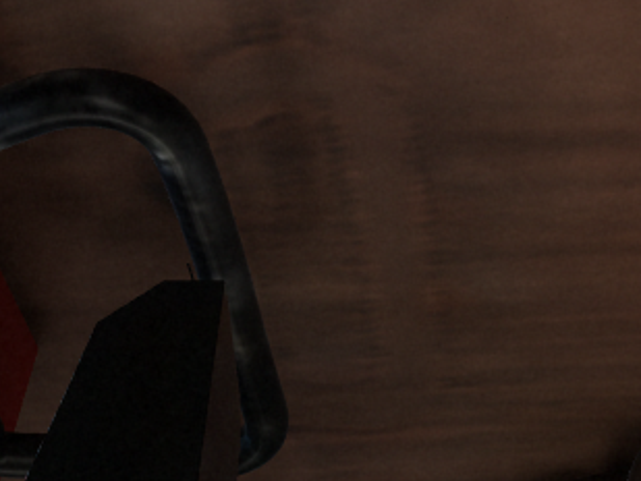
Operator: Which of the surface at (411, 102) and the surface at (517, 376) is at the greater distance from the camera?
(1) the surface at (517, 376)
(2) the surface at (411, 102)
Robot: 1
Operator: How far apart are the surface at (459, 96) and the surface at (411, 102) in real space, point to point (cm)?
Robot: 0.9 cm
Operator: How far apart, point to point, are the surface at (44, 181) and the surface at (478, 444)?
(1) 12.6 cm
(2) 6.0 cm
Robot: 1
